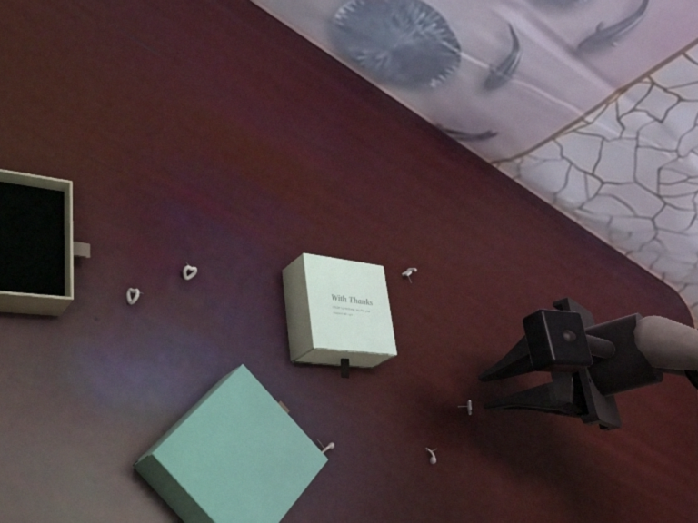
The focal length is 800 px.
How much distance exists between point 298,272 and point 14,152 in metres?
0.225

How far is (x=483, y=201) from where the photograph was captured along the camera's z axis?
853 millimetres

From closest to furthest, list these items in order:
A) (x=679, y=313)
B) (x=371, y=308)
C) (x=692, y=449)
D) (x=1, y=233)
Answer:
1. (x=1, y=233)
2. (x=371, y=308)
3. (x=692, y=449)
4. (x=679, y=313)

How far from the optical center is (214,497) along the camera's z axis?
20.15 inches

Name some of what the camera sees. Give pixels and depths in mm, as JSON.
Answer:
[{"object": "white small gift box", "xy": [337, 328], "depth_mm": 624}]

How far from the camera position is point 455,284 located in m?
0.773

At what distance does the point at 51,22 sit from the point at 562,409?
50.9 cm

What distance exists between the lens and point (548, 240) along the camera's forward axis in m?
0.888

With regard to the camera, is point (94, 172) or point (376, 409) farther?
point (376, 409)

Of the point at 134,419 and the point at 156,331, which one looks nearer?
the point at 134,419

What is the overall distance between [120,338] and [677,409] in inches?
24.99

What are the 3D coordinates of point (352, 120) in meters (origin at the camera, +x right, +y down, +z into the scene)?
(0.003, -0.140, 0.788)

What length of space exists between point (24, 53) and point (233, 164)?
0.181 meters

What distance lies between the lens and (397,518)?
24.59 inches

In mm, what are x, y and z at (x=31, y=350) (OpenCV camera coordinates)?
(-206, 58, 521)

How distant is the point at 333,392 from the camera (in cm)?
64.0

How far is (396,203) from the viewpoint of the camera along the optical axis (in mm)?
774

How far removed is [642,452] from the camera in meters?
0.826
